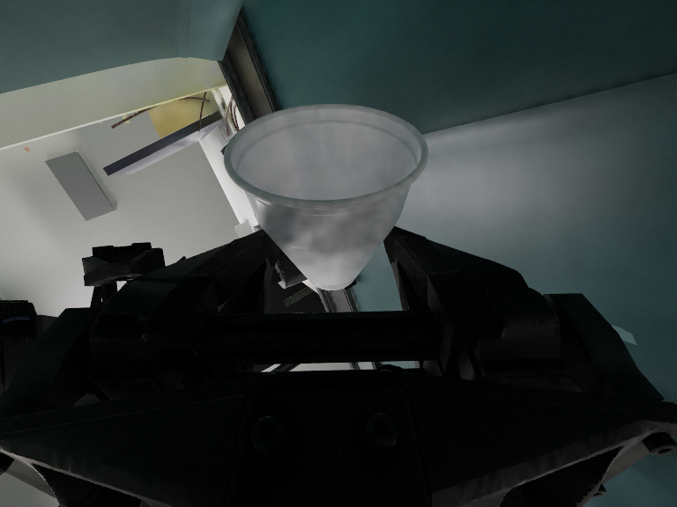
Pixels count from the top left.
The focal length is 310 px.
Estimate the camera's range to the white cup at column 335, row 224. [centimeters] 10.7
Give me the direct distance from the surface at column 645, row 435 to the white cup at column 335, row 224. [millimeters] 91
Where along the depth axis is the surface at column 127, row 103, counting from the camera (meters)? 0.600
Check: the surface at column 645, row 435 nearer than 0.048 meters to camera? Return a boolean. false
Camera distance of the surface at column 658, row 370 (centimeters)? 20.0
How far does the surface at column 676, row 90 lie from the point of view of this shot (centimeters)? 13.7
